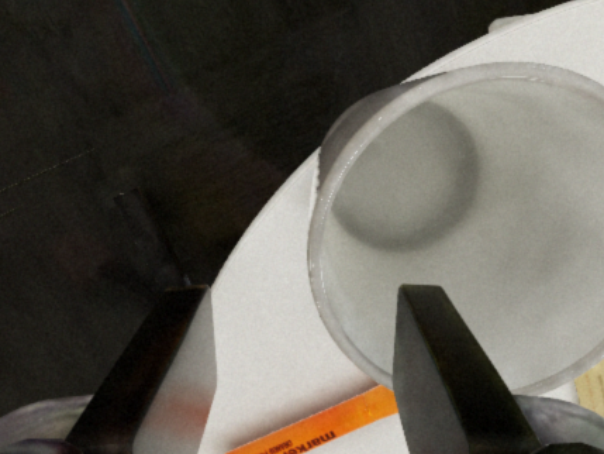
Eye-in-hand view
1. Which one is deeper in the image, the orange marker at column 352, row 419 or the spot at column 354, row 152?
orange marker at column 352, row 419
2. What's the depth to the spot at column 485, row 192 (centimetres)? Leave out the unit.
20.6
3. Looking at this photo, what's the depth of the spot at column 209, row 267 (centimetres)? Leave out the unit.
104.2
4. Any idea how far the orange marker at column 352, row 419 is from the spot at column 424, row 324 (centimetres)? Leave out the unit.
21.2
